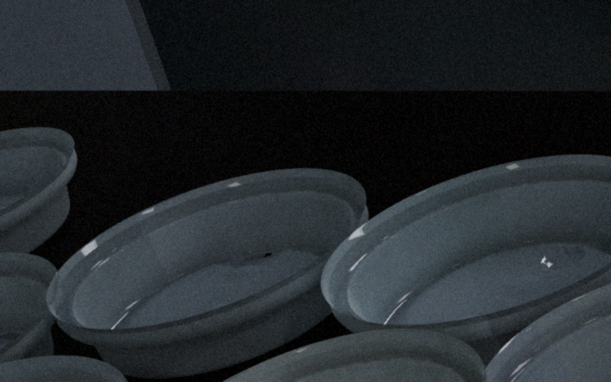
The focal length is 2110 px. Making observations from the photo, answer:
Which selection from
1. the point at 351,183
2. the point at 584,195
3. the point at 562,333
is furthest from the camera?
the point at 351,183

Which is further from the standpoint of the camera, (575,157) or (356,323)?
(575,157)

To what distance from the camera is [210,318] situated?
49.1cm

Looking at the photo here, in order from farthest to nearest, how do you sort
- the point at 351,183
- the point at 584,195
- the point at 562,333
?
the point at 351,183 → the point at 584,195 → the point at 562,333

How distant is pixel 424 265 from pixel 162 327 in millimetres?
67

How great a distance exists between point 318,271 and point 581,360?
0.086 m

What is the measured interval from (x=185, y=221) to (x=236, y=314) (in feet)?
0.251

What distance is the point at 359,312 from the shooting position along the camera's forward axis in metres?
0.489

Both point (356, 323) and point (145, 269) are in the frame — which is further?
point (145, 269)

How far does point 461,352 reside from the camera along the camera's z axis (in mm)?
422

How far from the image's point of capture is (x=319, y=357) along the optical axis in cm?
45.0

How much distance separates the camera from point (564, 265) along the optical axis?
1.626ft

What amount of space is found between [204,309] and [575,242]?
0.313 feet

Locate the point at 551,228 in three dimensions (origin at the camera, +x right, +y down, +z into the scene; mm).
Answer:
(60, 9, 513)

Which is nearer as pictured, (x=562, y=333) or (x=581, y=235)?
(x=562, y=333)

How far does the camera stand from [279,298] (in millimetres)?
494

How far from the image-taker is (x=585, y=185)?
50.4 cm

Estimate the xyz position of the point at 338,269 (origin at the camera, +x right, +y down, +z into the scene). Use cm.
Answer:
(0.8, 1.9, 49.8)

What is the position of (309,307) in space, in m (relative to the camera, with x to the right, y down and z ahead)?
(0.001, 0.028, 0.507)

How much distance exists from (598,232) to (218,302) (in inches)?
3.88

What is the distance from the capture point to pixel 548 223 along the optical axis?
0.513m

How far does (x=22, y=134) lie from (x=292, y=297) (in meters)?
0.195

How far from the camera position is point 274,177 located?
0.562m
